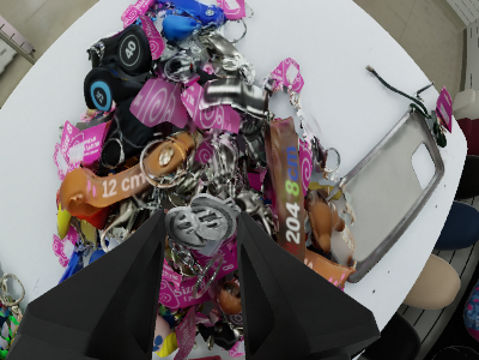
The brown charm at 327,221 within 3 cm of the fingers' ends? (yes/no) No
